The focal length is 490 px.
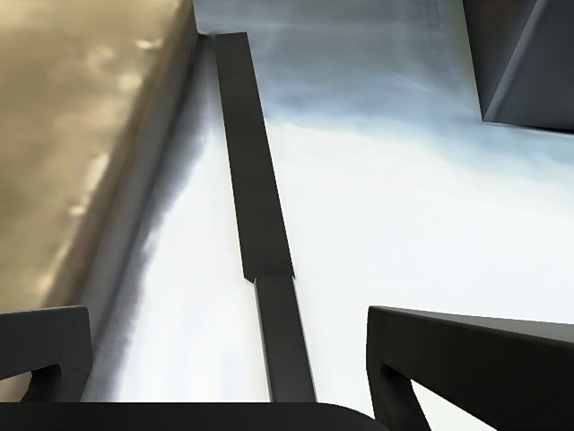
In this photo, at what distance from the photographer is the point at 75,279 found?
189 mm

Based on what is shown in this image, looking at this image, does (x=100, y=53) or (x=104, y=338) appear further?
(x=100, y=53)

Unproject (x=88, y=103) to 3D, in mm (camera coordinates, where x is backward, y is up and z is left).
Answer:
(-248, 56, 101)

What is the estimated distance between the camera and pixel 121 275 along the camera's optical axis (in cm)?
22.5

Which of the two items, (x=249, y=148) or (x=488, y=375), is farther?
(x=249, y=148)

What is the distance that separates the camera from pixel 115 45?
0.906 ft

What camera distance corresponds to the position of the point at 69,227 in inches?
7.99

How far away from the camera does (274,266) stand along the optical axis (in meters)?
0.236

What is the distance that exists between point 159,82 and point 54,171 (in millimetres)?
77

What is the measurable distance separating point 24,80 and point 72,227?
0.106 meters

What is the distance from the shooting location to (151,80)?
0.259m

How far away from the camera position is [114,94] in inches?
9.91

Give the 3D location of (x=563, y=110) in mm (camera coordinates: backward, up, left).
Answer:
(-289, 61, -161)

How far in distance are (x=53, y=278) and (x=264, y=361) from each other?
9.1 cm

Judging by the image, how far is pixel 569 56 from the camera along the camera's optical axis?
260mm

